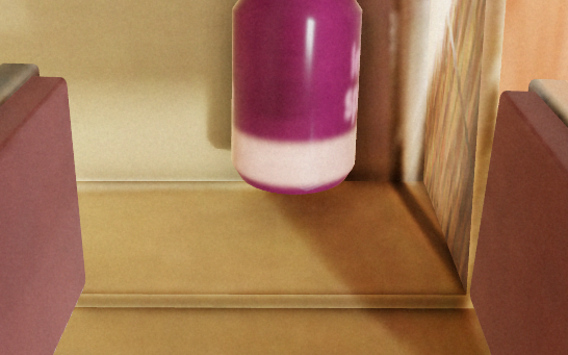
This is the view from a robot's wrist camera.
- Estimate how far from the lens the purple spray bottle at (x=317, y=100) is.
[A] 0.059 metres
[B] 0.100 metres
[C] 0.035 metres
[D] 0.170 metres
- D
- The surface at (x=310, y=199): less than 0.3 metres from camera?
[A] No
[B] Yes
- B
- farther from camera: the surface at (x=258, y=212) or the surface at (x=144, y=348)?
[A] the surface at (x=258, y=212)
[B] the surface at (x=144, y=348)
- A
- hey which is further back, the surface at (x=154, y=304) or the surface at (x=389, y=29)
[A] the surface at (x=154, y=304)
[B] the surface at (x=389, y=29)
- B
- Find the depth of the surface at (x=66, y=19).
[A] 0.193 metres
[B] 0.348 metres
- A
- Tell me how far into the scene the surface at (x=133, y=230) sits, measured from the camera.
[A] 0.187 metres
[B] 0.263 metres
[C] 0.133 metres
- A
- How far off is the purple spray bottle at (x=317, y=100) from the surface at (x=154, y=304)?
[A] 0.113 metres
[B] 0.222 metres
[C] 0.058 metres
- C
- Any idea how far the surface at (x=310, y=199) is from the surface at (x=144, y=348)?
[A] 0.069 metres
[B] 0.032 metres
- A
